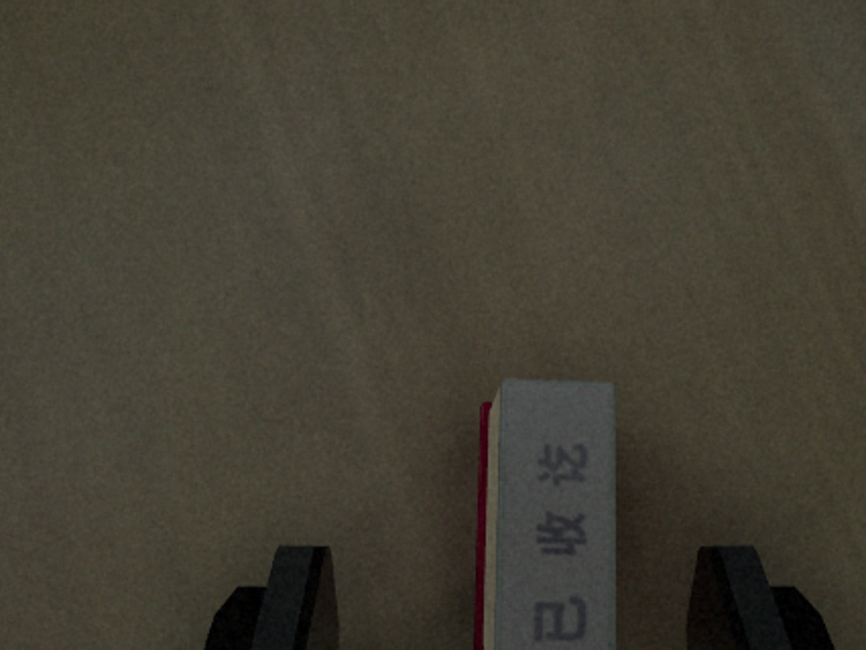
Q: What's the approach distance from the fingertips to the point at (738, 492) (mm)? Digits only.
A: 36
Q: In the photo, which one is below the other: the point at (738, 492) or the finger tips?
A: the finger tips
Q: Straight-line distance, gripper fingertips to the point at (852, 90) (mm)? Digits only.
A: 119
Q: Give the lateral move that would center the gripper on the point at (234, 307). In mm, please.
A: left 49
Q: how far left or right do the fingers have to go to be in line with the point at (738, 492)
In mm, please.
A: right 41
